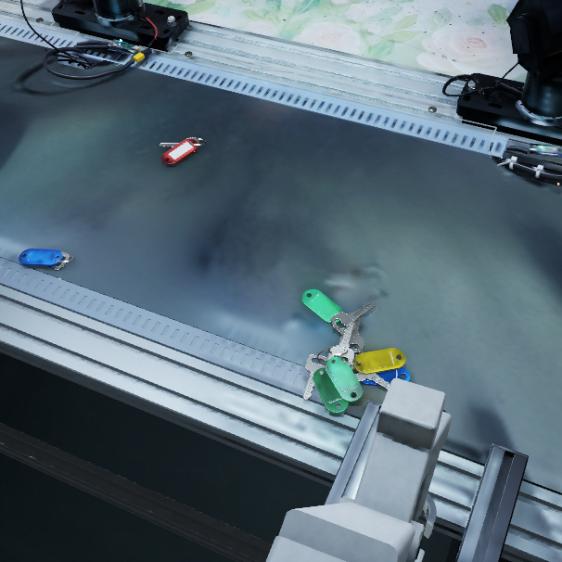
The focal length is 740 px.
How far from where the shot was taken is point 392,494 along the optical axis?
16.45 inches

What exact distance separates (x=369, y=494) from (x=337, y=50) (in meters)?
0.734

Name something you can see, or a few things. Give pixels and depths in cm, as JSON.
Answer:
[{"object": "red key tag", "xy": [172, 157], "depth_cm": 88.8}, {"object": "light green key tag", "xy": [342, 376], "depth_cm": 68.4}, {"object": "blue key tag", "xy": [50, 255], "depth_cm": 80.1}, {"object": "yellow key tag", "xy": [379, 359], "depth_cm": 69.2}]

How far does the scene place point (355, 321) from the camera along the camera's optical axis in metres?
0.728

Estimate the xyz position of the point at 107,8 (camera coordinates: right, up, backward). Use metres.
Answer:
(-0.242, 0.378, -1.025)

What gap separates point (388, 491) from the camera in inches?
16.49

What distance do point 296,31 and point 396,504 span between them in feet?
2.587

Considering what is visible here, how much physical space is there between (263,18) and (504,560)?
80.4cm

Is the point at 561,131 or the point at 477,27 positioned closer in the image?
the point at 561,131

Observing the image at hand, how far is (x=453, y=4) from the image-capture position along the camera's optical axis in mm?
1058

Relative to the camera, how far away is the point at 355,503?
42.0 centimetres

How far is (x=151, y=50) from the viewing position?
1.016m

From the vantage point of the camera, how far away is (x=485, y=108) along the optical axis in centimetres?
88.2

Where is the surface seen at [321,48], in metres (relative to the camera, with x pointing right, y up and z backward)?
(0.056, 0.321, -1.017)

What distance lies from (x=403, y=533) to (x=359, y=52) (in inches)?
31.48

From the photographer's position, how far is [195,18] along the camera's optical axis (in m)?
1.081

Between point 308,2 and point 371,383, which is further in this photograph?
point 308,2

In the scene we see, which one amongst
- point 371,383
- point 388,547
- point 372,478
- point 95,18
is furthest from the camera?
point 95,18
